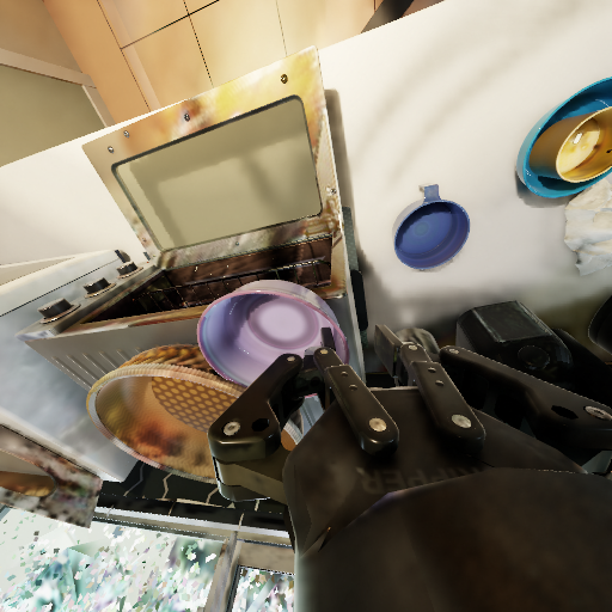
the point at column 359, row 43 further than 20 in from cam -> no
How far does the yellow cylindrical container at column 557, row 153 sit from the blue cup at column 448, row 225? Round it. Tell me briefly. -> I get 5 in.
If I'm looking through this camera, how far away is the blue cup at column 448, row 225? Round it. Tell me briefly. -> Approximately 14 in.
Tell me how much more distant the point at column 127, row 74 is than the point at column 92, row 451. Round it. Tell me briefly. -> The point at column 127, row 74 is 25 in farther back.
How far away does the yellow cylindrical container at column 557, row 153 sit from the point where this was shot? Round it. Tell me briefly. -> The depth is 10 in.
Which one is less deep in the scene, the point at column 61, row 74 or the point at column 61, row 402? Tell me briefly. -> The point at column 61, row 402 is closer.
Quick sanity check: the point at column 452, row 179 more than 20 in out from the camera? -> no
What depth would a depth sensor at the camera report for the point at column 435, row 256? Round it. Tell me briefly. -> Maybe 15 in.
